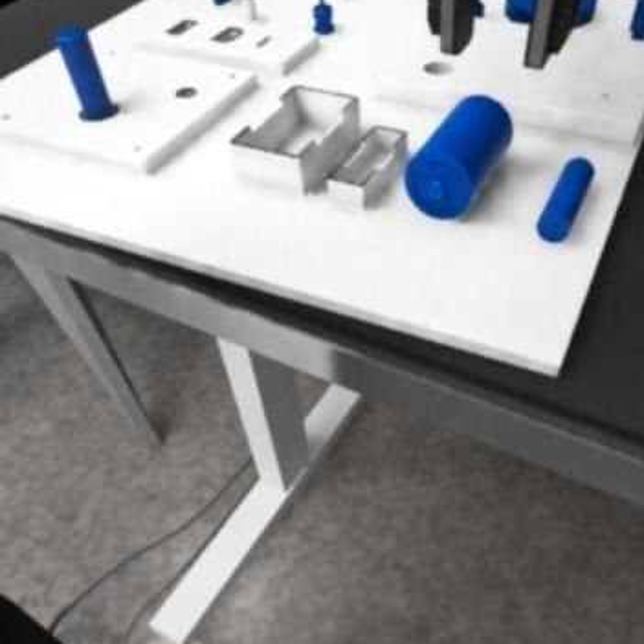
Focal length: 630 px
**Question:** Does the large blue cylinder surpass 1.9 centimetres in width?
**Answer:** Yes.

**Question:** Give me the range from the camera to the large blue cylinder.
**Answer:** Approximately 27.4 centimetres.

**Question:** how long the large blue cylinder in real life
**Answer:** Approximately 6.5 centimetres.

